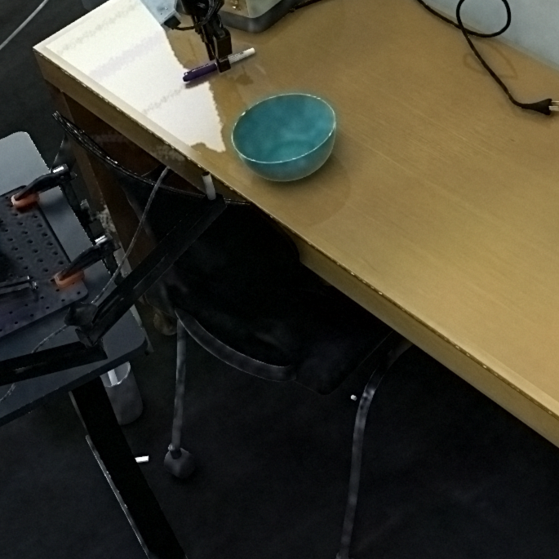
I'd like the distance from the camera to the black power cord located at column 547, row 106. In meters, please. 2.43 m
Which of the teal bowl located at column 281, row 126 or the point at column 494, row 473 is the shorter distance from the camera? the teal bowl located at column 281, row 126
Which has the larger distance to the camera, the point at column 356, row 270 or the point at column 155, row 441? the point at column 155, row 441
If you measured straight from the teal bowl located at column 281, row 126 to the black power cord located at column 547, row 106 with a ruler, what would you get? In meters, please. 0.44 m
